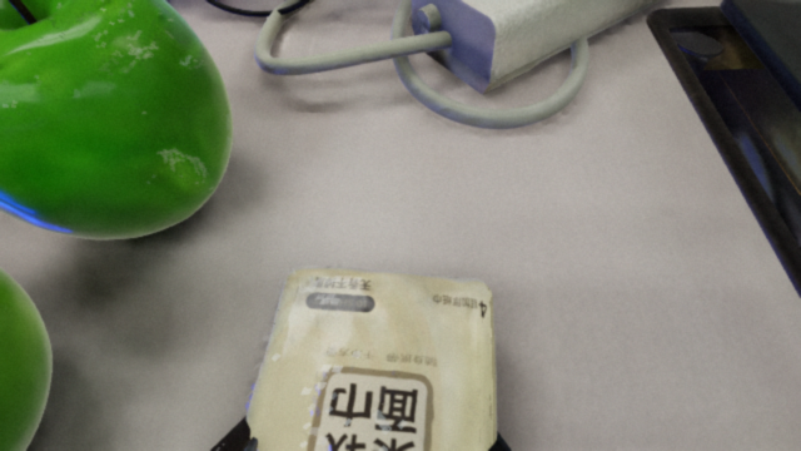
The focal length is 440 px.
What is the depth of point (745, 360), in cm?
11.9
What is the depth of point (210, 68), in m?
0.134
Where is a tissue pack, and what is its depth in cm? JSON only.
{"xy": [431, 395], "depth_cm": 8.9}
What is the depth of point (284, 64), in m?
0.186
